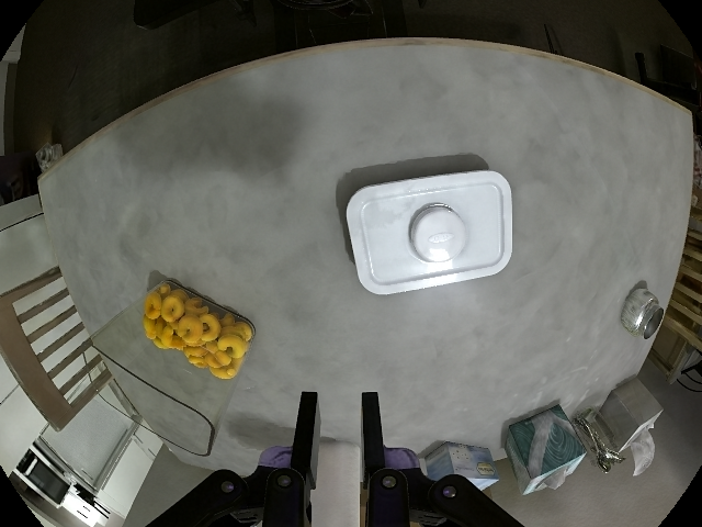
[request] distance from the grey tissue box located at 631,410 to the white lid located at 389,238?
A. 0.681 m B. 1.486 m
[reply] A. 0.681 m
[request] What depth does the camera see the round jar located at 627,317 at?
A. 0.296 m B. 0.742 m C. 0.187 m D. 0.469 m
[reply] A. 0.296 m
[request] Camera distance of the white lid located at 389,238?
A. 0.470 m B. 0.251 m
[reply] B. 0.251 m
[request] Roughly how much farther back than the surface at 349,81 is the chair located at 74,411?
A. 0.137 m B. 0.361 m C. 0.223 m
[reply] C. 0.223 m
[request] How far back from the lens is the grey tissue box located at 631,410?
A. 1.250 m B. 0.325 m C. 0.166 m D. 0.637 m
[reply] B. 0.325 m
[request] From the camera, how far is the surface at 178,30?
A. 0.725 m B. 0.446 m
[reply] A. 0.725 m
